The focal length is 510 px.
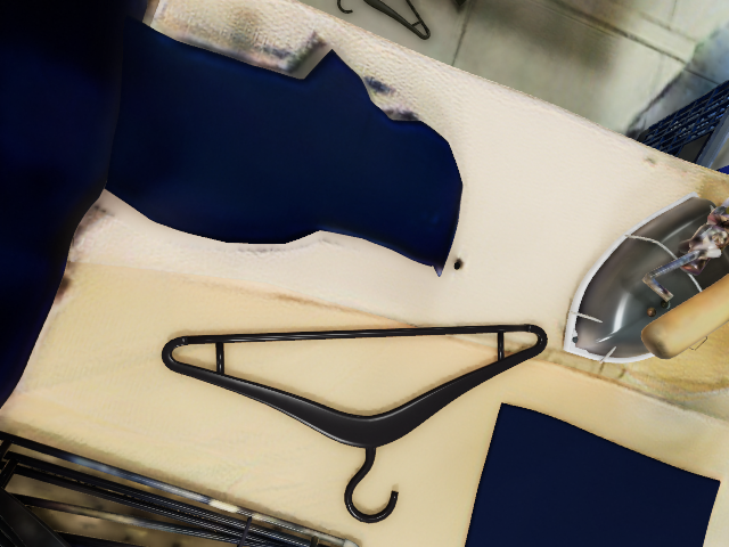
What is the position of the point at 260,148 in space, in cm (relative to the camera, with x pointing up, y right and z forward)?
(11.6, -9.7, 46.9)

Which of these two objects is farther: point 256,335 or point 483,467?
point 483,467

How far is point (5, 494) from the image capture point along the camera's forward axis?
39.4 centimetres

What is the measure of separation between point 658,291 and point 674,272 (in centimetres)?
6.8

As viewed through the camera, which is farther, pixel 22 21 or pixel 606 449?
pixel 606 449

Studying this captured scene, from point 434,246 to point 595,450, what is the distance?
0.27m

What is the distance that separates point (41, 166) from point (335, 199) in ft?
0.78

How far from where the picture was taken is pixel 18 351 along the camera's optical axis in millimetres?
405

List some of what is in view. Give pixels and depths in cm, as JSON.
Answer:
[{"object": "black plastic hanger", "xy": [365, 426], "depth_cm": 47.5}, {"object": "steam iron", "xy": [648, 305], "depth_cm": 48.6}]

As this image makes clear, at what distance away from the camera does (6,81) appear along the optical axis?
1.099ft

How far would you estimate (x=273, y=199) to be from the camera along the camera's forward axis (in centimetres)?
47.7

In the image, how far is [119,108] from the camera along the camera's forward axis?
17.01 inches

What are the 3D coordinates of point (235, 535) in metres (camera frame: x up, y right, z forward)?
(-0.232, -0.115, 0.448)

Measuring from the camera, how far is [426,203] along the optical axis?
1.611 ft

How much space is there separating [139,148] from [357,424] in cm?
31.7

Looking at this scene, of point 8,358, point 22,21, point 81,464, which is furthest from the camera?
point 81,464

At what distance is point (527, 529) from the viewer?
500 millimetres

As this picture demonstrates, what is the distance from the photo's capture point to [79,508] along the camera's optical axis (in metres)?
0.42
